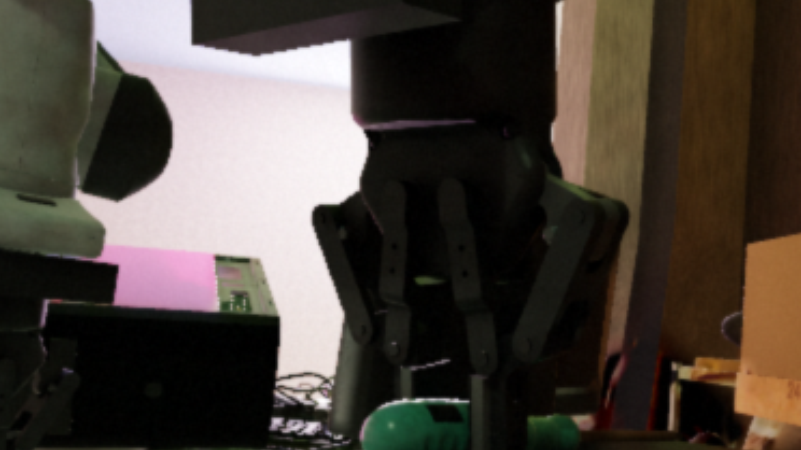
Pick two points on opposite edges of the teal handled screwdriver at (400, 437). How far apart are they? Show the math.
Physical size ~ 3.9 cm
Edges: (361, 437), (468, 437)
Size in pixels = 468 - 361 = 107 px
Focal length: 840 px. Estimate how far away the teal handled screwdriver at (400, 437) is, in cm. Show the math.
Distance = focal length * physical size / size in pixels = 840 * 3.9 / 107 = 30.6 cm
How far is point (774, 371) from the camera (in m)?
1.600
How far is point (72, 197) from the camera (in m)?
0.538
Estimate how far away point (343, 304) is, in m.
0.330
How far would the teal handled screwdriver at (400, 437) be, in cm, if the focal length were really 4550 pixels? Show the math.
Distance = focal length * physical size / size in pixels = 4550 * 3.9 / 107 = 165.8 cm
